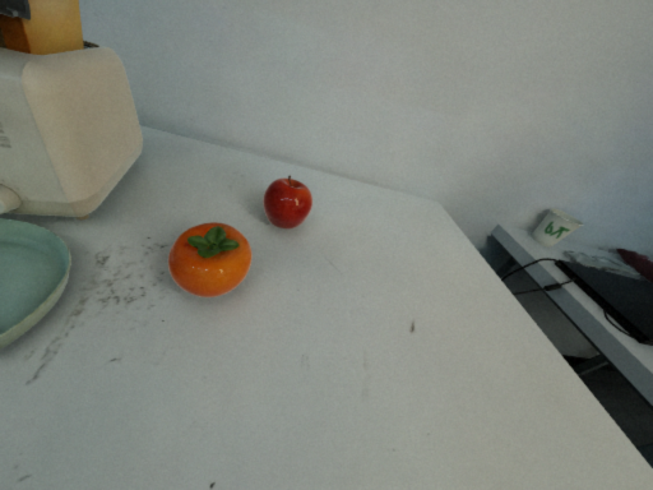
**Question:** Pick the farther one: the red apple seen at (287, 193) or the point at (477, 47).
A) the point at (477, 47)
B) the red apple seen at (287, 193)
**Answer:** A

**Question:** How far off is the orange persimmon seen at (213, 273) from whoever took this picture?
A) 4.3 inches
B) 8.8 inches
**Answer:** B

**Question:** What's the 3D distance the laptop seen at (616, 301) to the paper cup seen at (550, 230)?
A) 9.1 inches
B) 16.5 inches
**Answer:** A

